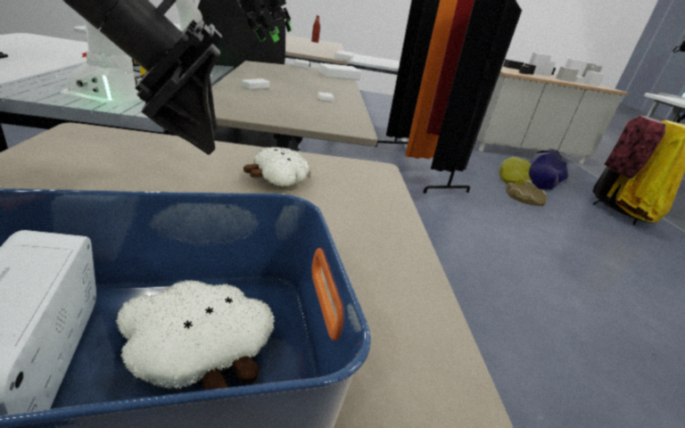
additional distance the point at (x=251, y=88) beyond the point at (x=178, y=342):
121.7 centimeters
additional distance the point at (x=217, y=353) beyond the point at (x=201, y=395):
9.3 centimeters
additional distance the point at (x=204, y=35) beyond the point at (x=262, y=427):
21.1 centimeters
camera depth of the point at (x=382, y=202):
57.8 centimeters
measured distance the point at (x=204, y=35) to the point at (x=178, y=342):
32.2 centimeters
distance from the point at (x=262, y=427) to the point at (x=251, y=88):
144.1 centimeters
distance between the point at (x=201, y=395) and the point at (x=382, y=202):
43.9 centimeters
